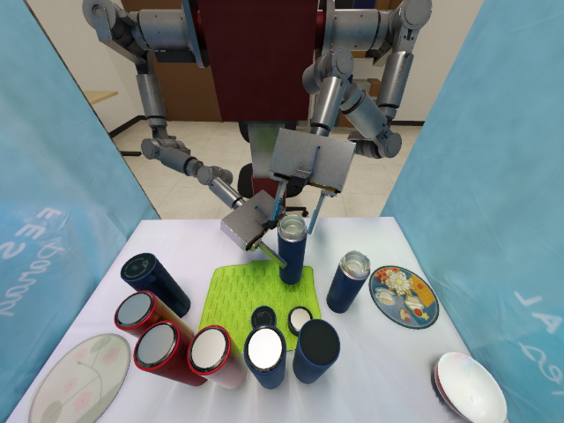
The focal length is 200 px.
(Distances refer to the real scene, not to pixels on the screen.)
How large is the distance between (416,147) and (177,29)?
2.489ft

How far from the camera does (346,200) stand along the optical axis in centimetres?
198.2

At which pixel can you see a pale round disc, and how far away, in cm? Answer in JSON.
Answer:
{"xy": [81, 377], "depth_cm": 43.3}

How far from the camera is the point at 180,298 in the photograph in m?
0.49

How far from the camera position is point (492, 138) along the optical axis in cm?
41.2

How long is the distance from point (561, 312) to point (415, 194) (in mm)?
411

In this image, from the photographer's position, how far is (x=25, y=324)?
0.43 meters

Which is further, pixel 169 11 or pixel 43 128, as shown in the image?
pixel 169 11

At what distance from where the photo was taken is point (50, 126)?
1.534 feet

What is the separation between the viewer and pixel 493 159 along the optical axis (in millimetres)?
409

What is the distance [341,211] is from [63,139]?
5.809 feet

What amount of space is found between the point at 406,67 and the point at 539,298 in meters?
0.53

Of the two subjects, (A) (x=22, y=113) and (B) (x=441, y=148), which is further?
(B) (x=441, y=148)

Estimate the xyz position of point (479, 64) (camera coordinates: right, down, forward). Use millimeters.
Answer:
(441, -327, 441)

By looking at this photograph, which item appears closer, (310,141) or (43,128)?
(310,141)

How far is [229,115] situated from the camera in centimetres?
59.1

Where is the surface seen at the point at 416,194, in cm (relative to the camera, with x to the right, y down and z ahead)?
(44.1, -5.6, 64.9)

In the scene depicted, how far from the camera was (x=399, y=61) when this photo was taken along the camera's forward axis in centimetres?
47.1

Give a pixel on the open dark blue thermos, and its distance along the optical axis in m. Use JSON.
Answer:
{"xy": [348, 278], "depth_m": 0.404}
